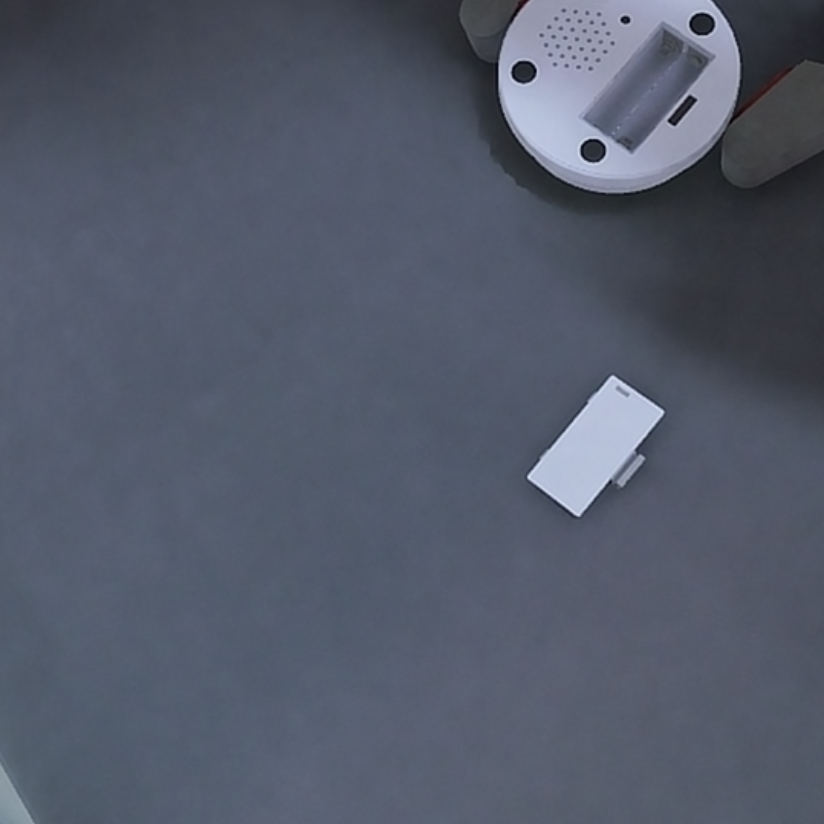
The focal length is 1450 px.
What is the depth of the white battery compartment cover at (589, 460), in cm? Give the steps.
True span ≈ 5.0 cm
Endpoints: (556, 501), (643, 397)
Span in pixels = √((643 − 556)² + (501 − 397)²) = 136 px
Distance = focal length × true span ÷ span in pixels = 1450 × 5.0 ÷ 136 = 53.3 cm
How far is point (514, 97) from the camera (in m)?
0.533
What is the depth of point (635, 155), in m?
0.519
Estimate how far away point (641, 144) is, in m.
0.522
